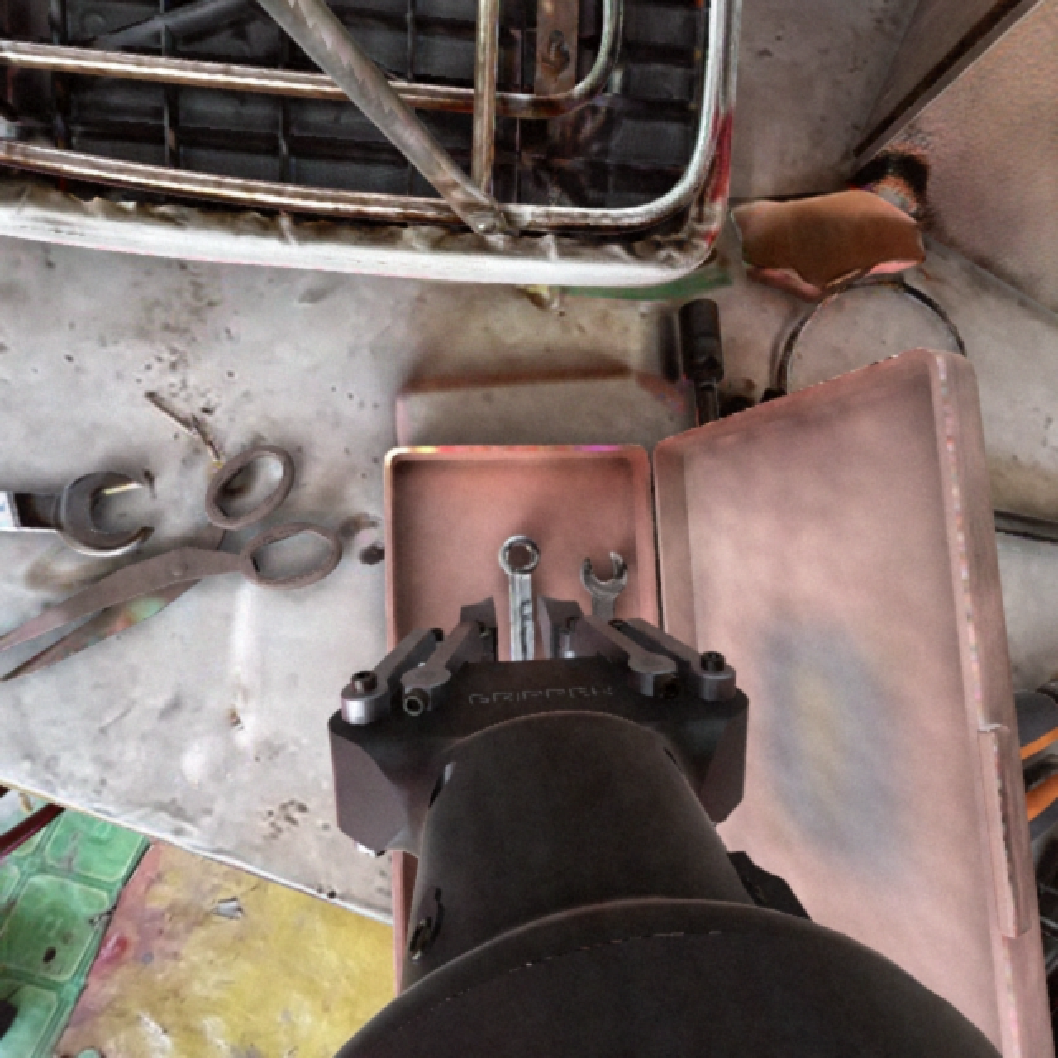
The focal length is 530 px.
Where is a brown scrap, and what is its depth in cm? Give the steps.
Location: (782, 248)
Opposite edges: (824, 191), (830, 292)
Size in pixels = √((830 − 824)² + (292 − 191)²) = 101 px
Real size ≈ 5.3 cm
Depth = focal length × real size ÷ size in pixels = 530 × 5.3 ÷ 101 = 27.8 cm
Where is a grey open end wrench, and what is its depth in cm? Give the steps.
Location: (610, 589)
Opposite edges: (588, 592), (627, 579)
Size in pixels = √((627 − 588)² + (592 − 579)²) = 41 px
Real size ≈ 1.9 cm
Depth = focal length × real size ÷ size in pixels = 530 × 1.9 ÷ 41 = 24.6 cm
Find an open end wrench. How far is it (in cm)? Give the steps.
Location: (71, 524)
Opposite edges: (77, 479), (77, 550)
Size in pixels = 550 − 479 = 71 px
Real size ≈ 2.8 cm
Depth = focal length × real size ÷ size in pixels = 530 × 2.8 ÷ 71 = 20.9 cm
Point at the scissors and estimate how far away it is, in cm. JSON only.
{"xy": [144, 592], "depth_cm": 21.6}
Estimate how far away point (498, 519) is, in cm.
24.3
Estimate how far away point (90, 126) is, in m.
0.194
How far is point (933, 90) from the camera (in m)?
0.241
